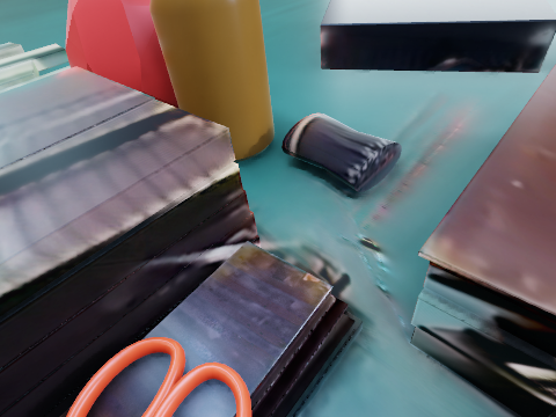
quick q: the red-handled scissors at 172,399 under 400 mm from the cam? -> Yes.
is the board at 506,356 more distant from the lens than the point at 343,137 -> No.
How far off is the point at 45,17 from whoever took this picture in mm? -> 983 mm.
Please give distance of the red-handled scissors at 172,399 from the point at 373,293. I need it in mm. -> 133 mm.
